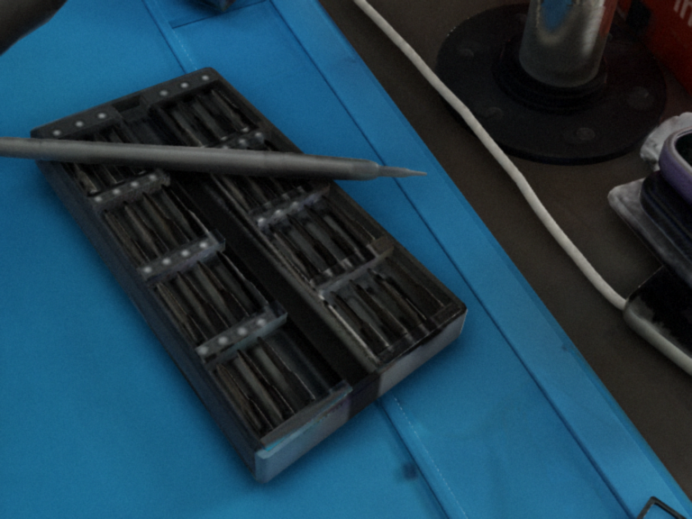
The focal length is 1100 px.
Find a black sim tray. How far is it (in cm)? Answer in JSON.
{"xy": [650, 503], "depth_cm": 32.1}
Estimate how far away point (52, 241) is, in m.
0.380
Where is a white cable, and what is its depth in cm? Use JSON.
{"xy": [557, 230], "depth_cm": 38.9}
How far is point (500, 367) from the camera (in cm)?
35.3
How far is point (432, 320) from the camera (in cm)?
34.3
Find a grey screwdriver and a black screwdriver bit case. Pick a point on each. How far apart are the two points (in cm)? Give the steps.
Grey screwdriver: pixel (197, 160), depth ≈ 37.7 cm
Black screwdriver bit case: pixel (291, 311), depth ≈ 34.9 cm
Difference across the image ≈ 6.1 cm
Depth difference = 37.7 − 34.9 = 2.8 cm
Total distance = √(difference across the image² + depth difference²) = √(6.1² + 2.8²) = 6.7 cm
